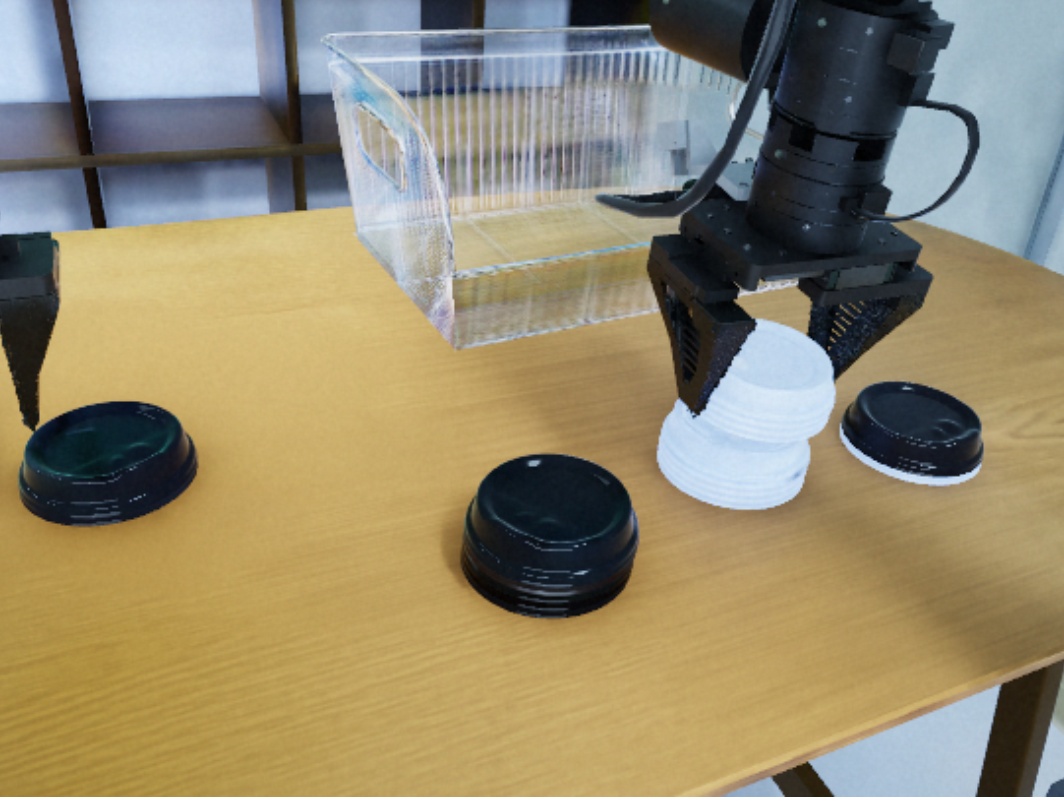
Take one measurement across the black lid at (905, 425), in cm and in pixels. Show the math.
True span ≈ 7.9 cm
Edges: (848, 406), (983, 451)
Span in pixels = √((983 - 848)² + (451 - 406)²) = 142 px
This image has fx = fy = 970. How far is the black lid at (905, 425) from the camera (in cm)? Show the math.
Distance from the camera = focal length × true span / span in pixels = 970 × 7.9 / 142 = 54.0 cm
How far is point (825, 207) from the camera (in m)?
0.43
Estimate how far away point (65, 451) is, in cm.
47.5
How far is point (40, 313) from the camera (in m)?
0.38
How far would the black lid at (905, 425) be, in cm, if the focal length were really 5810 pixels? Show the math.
Distance from the camera = focal length × true span / span in pixels = 5810 × 7.9 / 142 = 323.2 cm
